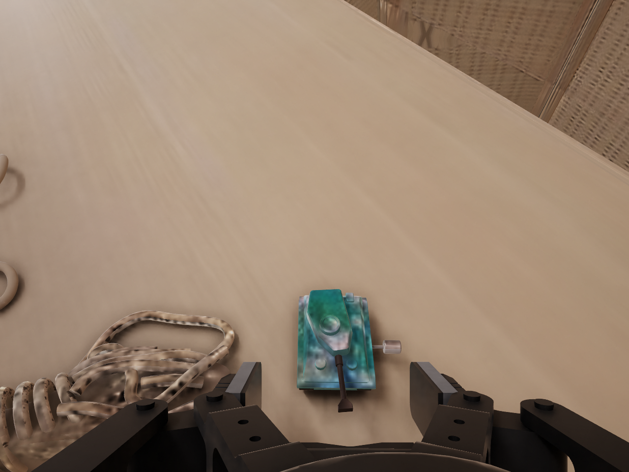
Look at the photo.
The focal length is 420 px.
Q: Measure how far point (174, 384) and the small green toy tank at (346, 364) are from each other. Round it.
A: 7 cm.
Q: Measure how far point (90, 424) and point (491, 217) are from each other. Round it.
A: 24 cm.
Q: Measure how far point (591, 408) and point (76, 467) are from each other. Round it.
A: 21 cm.
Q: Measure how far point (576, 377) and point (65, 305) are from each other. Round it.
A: 26 cm.
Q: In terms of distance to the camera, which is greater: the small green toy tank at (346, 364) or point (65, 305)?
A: Point (65, 305).
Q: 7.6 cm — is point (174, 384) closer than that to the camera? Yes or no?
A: No.
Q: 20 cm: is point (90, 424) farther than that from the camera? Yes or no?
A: No.
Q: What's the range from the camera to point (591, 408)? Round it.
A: 19 cm.
